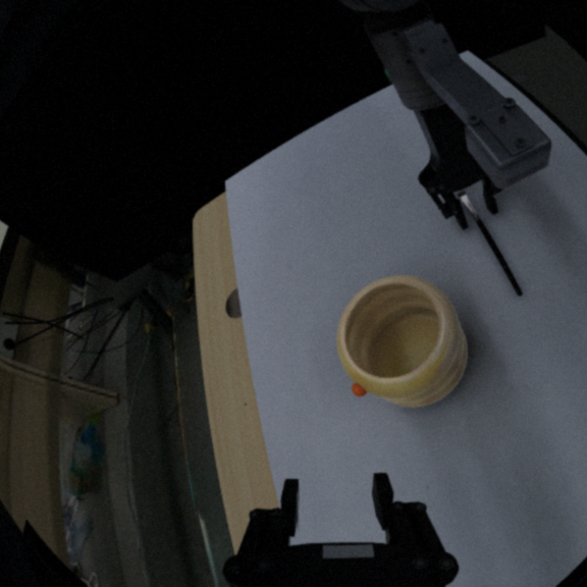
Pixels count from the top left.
The hand-frame displacement from the fingertips to the cream ribbed cup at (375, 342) is 4.9 cm to the right, 2.3 cm up and 21.0 cm forward.
The fingertips would draw level with the black makeup brush after a forward move of 17.0 cm.
The off-center distance of the point at (399, 27) from the gripper centerline is 5.1 cm to the right.
The fingertips would draw level with the point at (399, 27) after a forward move of 8.6 cm.
The point at (483, 114) has a depth from the camera of 19.9 cm.
